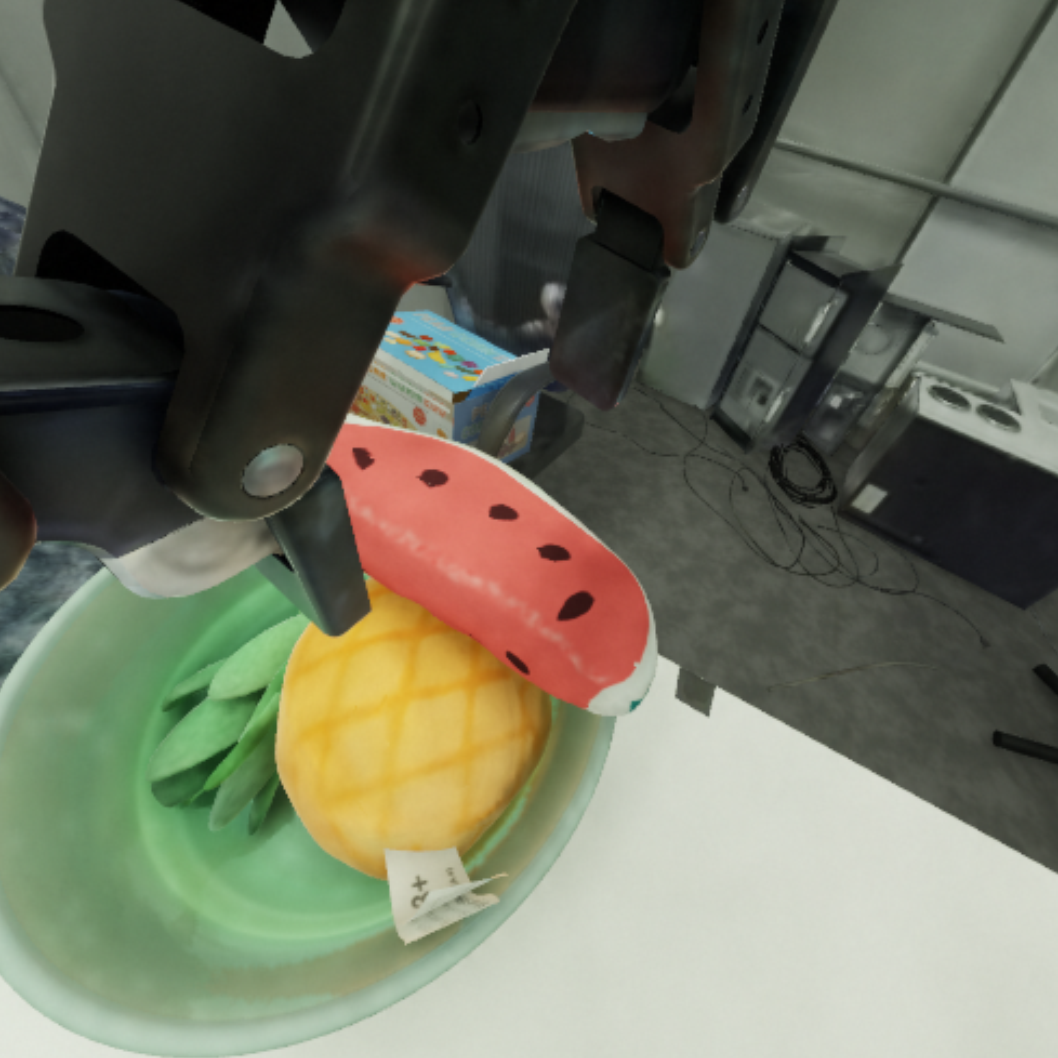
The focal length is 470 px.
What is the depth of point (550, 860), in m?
0.117
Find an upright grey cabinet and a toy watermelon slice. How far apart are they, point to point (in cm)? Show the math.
Upright grey cabinet: at (786, 360), depth ≈ 153.6 cm
Toy watermelon slice: at (548, 598), depth ≈ 12.5 cm
Offset across the image ≈ 78.6 cm
Depth offset = 153.6 - 12.5 = 141.1 cm
Total distance = √(offset across the image² + depth offset²) = √(78.6² + 141.1²) = 161.5 cm
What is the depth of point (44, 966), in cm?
9.1
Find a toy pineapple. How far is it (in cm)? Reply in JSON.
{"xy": [353, 751], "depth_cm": 12.8}
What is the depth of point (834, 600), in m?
1.344
